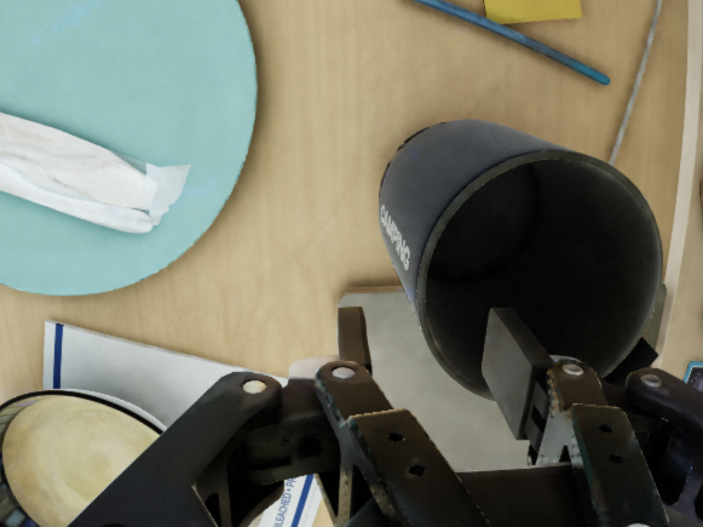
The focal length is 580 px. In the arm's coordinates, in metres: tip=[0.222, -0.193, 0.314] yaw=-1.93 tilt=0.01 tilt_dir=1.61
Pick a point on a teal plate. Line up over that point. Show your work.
Teal plate: at (107, 41)
Where the gripper would land: (362, 190)
Error right in the image ≈ -0.165 m
Error up in the image ≈ 0.099 m
Image right, in the arm's axes = (cos(yaw), sin(yaw)) = (cos(-1.93), sin(-1.93)) = (-0.352, -0.936)
Image up, in the arm's axes = (-sin(yaw), cos(yaw)) = (0.936, -0.352)
Move = error right × image right + error up × image up = -0.165 × (-0.352, -0.936) + 0.099 × (0.936, -0.352) = (0.151, 0.120) m
Target = tip + move = (0.222, -0.193) + (0.151, 0.120) = (0.373, -0.073) m
Length of the move = √(0.151² + 0.120²) = 0.193 m
Already lined up (within 0.02 m)? 0.193 ≥ 0.02, so no
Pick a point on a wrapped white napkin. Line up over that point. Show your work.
Wrapped white napkin: at (0, 145)
Where the gripper would land: (362, 190)
Error right in the image ≈ -0.242 m
Error up in the image ≈ 0.035 m
Image right, in the arm's axes = (cos(yaw), sin(yaw)) = (cos(-1.93), sin(-1.93)) = (-0.352, -0.936)
Image up, in the arm's axes = (-sin(yaw), cos(yaw)) = (0.936, -0.352)
Move = error right × image right + error up × image up = -0.242 × (-0.352, -0.936) + 0.035 × (0.936, -0.352) = (0.118, 0.214) m
Target = tip + move = (0.222, -0.193) + (0.118, 0.214) = (0.340, 0.021) m
Length of the move = √(0.118² + 0.214²) = 0.244 m
Already lined up (within 0.02 m)? 0.244 ≥ 0.02, so no
